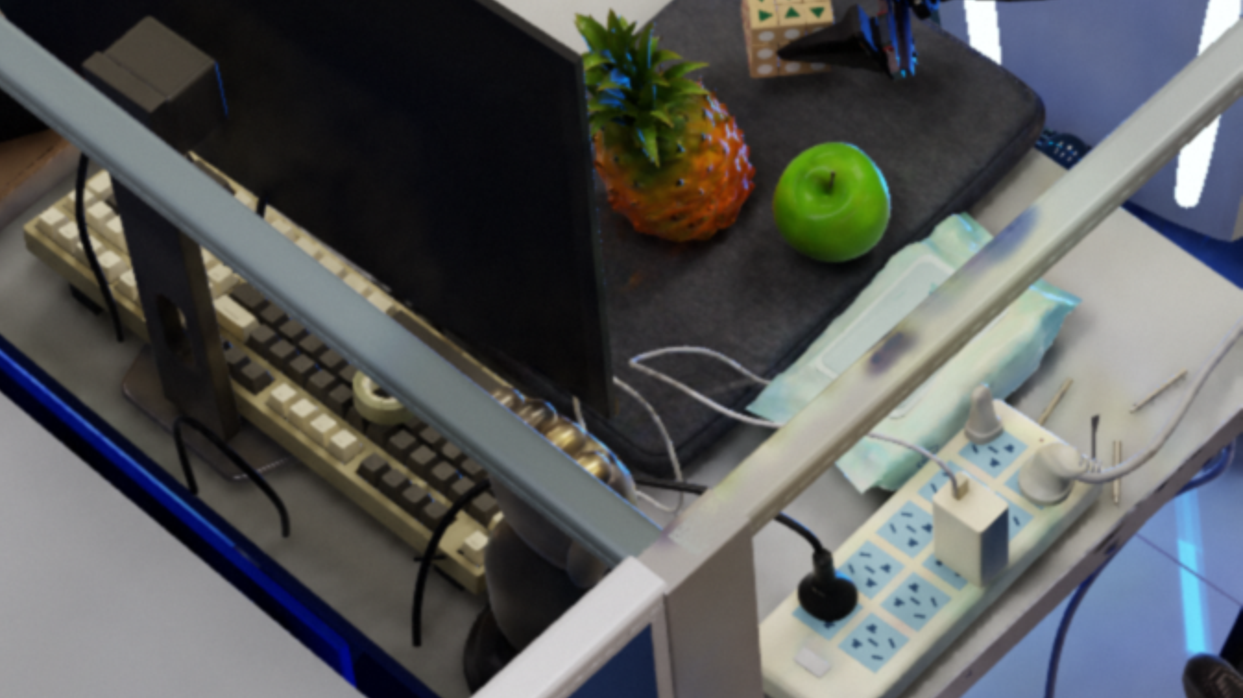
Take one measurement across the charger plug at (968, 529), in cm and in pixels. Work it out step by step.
Physical size: about 5.0 cm
Opposite edges: (932, 529), (1008, 529)
Size in the image = 1008 - 932 = 76 px
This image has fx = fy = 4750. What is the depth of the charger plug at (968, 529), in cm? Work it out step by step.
Distance = focal length * physical size / size in the image = 4750 * 5.0 / 76 = 312.5 cm
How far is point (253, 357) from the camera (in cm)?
323.9
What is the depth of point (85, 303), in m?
3.327
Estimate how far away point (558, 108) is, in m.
2.802
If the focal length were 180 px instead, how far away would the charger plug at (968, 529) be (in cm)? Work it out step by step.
Distance = focal length * physical size / size in the image = 180 * 5.0 / 76 = 11.8 cm
